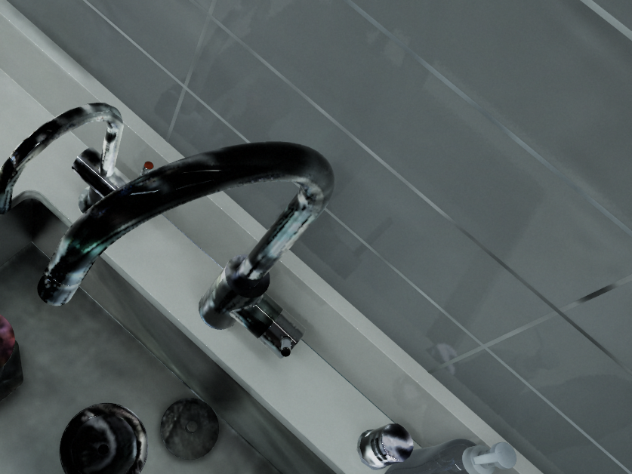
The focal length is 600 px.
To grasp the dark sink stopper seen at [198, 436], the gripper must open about 0.081 meters.
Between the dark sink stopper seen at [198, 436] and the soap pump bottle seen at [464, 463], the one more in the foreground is the soap pump bottle.
